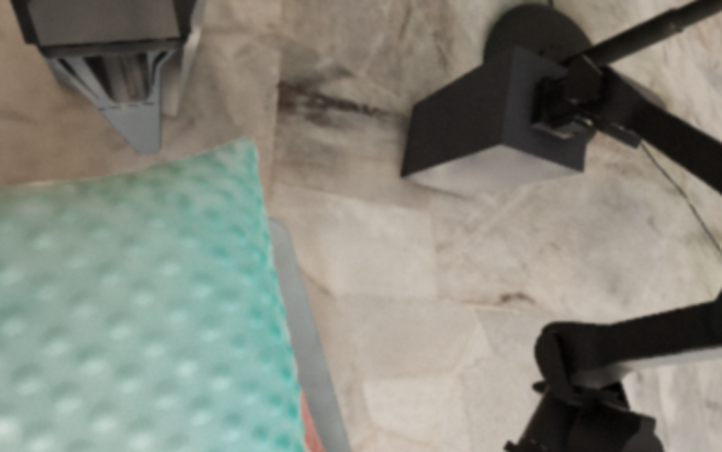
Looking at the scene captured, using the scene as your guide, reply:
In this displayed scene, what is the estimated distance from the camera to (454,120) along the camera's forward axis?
75.3 centimetres

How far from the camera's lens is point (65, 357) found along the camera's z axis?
325mm

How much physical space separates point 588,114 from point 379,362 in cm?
54.8

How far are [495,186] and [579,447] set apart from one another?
1.571 ft

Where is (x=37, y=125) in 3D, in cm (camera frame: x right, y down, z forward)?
(-40.5, -13.6, 75.5)

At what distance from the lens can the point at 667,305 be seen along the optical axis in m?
1.123

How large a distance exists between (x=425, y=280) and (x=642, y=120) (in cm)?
52.7

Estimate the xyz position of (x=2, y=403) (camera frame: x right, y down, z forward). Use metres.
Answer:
(-0.178, 0.089, 0.318)

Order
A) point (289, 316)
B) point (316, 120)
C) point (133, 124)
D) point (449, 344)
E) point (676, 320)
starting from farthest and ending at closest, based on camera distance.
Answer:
point (449, 344), point (316, 120), point (289, 316), point (676, 320), point (133, 124)

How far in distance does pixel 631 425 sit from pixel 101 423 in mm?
376

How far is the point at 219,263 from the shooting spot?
35.9 cm

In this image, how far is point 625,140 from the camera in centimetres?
50.9

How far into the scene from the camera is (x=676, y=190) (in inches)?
45.61

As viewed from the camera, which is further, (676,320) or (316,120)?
(316,120)

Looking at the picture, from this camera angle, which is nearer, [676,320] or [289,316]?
[676,320]

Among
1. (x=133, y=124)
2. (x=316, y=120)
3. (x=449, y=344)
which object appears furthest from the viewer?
(x=449, y=344)

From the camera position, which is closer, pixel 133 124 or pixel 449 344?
pixel 133 124

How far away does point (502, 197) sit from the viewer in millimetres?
985

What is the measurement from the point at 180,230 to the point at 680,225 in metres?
1.209

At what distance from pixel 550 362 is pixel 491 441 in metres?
0.543

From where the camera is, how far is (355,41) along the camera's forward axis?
0.901 meters

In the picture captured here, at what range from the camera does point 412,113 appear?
0.924 meters

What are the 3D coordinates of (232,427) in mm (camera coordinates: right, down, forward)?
(-71, 118, 341)
